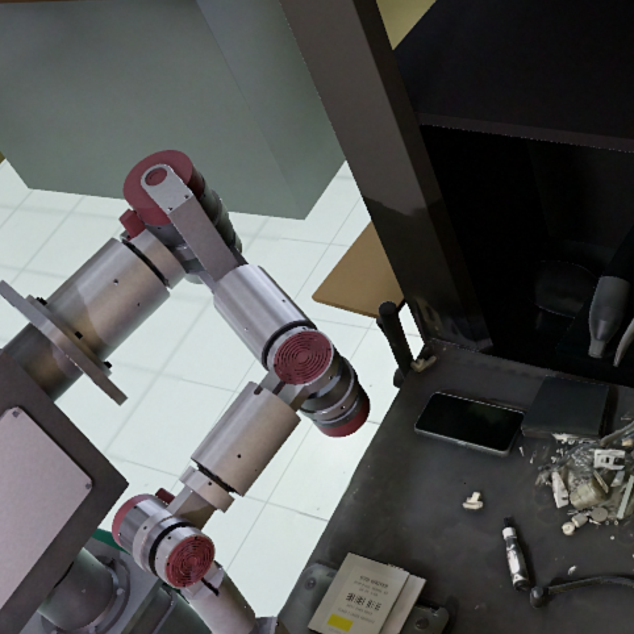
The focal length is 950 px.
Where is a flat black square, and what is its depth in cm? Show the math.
Pixel: (563, 414)
Endpoints: (531, 404), (607, 417)
Span in pixels = √((607 − 531)² + (417 − 404)²) = 77 px
Actual span ≈ 11.4 cm
Depth = focal length × actual span / span in pixels = 950 × 11.4 / 77 = 140.6 cm
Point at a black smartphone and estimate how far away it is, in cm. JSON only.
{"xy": [442, 417], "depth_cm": 149.4}
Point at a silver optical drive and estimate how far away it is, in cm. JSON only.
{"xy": [378, 614], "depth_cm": 129.9}
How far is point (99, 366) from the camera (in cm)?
116.1
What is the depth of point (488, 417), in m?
1.47
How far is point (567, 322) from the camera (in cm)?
179.5
